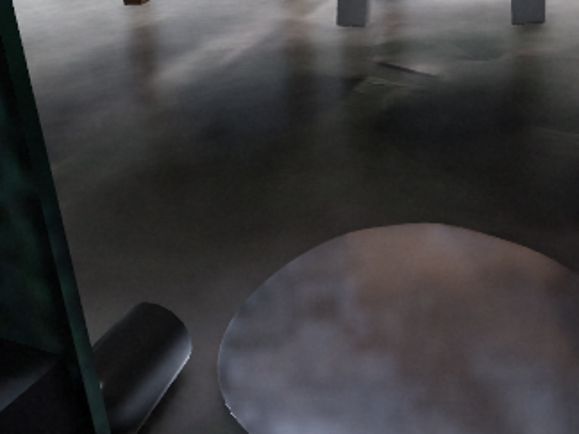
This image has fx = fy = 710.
Question: How far into the scene is the rounded disc at column 440, row 392, counting from the camera (m)? Just the number.
Answer: 0.373

Question: How far into the scene is the spot at pixel column 401, row 158, counting from the camera (m)? Just the number.
Answer: 0.642

Question: How far into the scene is the spot at pixel column 424, row 150, counting from the camera (m)? Just the number.
Answer: 0.652

Question: How far into the scene is the spot at pixel column 227, row 227, counting from the camera (m)? Just the number.
Answer: 0.554

Question: How far into the scene is the spot at pixel column 33, row 220, counting from the camera (m)? Just the number.
Answer: 0.162

Question: How far into the scene is the spot at pixel column 419, row 250, counting from the camera (m)? Just the number.
Answer: 0.481

